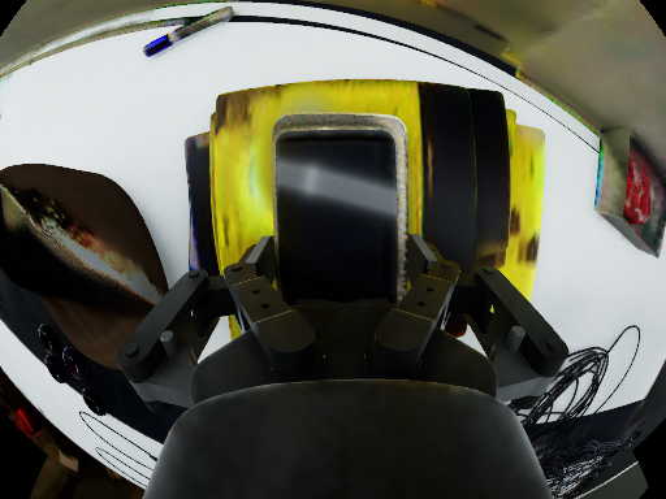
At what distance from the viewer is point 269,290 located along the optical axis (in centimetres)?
8.6

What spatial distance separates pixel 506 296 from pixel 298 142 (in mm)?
121

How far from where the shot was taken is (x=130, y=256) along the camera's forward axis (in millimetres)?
162

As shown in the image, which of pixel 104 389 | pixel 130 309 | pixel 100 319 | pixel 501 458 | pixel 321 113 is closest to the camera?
pixel 501 458

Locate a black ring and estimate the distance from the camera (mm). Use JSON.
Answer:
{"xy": [96, 400], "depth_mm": 244}

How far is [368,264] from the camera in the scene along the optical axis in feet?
0.48

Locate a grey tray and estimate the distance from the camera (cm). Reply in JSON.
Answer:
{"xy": [613, 142], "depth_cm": 15.9}

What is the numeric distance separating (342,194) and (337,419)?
0.12 m

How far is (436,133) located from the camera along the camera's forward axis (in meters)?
0.15

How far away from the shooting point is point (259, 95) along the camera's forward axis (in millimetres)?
152

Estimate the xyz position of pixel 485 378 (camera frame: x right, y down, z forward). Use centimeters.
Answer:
(3.8, 3.2, 5.5)

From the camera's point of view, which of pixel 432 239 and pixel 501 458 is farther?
pixel 432 239

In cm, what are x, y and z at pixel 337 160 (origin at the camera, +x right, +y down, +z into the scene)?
(0.2, -4.6, 13.7)

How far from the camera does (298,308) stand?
86 mm

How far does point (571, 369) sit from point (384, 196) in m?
0.33

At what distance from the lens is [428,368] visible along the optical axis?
0.200ft

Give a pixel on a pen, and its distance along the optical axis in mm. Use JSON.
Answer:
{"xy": [181, 31], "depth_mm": 164}

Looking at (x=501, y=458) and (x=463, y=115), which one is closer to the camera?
(x=501, y=458)

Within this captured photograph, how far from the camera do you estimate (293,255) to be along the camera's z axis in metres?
0.15

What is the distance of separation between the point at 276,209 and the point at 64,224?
162 mm
